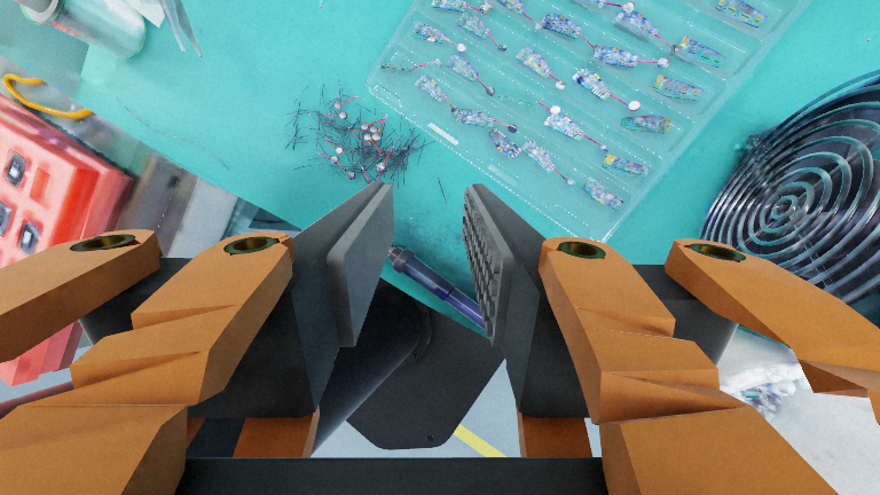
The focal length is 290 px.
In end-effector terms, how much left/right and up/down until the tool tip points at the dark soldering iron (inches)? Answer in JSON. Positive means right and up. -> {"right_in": 0.5, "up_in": -3.5}
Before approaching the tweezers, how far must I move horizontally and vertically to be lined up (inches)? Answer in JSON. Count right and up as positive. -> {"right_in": -6.4, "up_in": 3.7}
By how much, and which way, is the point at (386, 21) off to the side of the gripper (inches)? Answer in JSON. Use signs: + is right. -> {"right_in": -1.5}
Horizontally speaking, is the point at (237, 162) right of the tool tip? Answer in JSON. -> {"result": false}
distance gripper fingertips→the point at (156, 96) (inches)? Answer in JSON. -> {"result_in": 15.7}
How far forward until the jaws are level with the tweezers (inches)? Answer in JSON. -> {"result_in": 5.1}
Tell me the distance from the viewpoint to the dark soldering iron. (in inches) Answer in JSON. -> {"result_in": 8.7}
